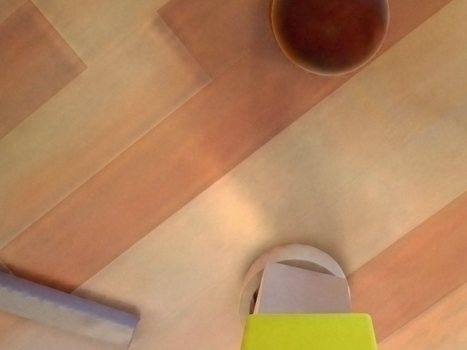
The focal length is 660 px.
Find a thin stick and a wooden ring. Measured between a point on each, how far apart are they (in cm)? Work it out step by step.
Thin stick: pixel (14, 301), depth ≈ 24.3 cm
Wooden ring: pixel (317, 263), depth ≈ 23.5 cm
Offset in the image plane ≈ 11.3 cm
Depth offset = 24.3 − 23.5 = 0.8 cm
Distance = √(offset in the image plane² + depth offset²) = √(11.3² + 0.8²) = 11.3 cm
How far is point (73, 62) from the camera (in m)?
0.233
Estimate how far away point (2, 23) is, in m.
0.229
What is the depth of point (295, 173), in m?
0.244
